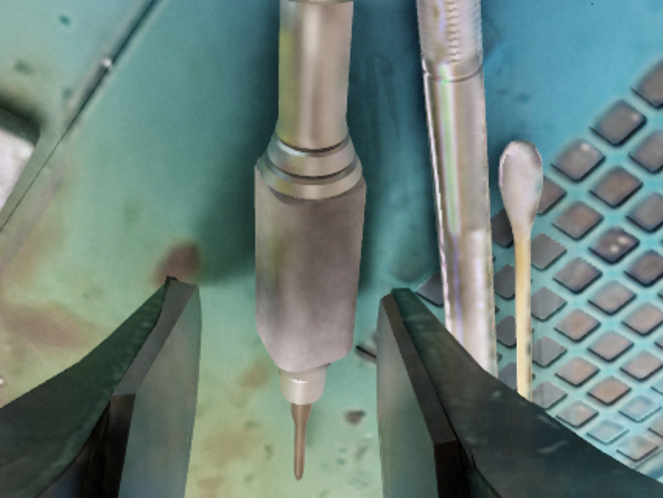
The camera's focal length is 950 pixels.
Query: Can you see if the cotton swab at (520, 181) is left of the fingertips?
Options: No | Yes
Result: No
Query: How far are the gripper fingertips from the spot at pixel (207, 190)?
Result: 0.7 inches
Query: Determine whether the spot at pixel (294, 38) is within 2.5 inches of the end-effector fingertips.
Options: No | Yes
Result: Yes
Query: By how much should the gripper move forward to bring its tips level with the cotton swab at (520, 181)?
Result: 0.3 inches
